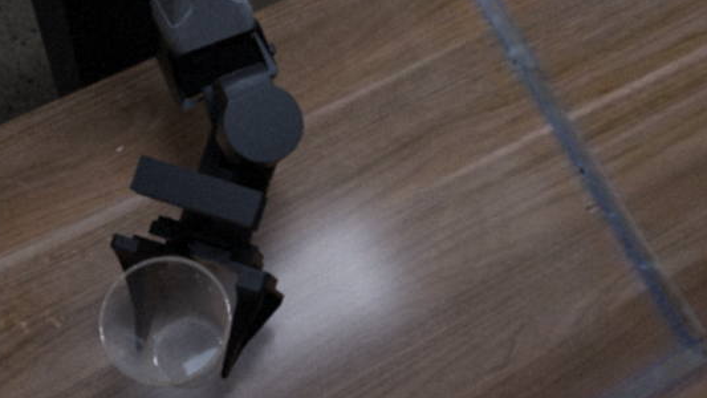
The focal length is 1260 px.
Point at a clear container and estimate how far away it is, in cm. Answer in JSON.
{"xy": [166, 327], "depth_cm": 102.7}
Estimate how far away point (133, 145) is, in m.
1.09
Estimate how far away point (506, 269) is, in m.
1.11
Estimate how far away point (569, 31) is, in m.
1.19
